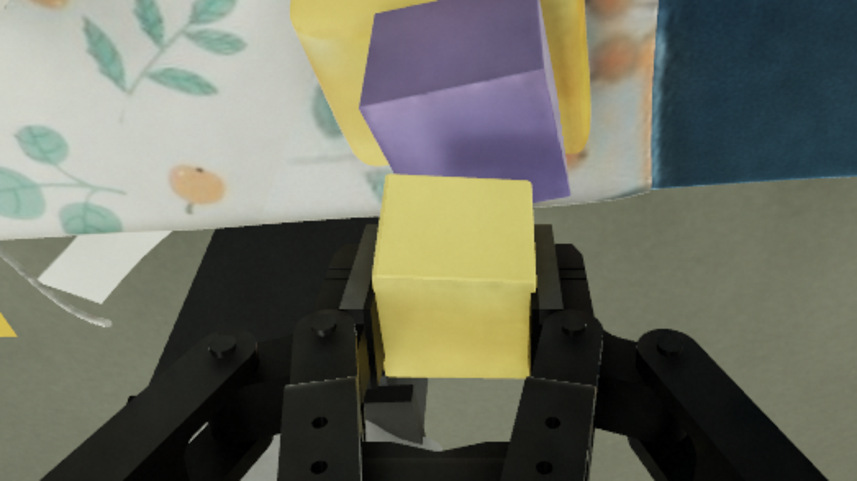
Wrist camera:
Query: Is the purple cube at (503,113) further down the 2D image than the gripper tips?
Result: no
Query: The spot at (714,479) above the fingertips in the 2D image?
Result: no
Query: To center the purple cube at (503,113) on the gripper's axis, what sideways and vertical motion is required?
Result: 1.1 cm right, 2.6 cm up
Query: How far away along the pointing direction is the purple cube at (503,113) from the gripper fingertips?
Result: 3.9 cm
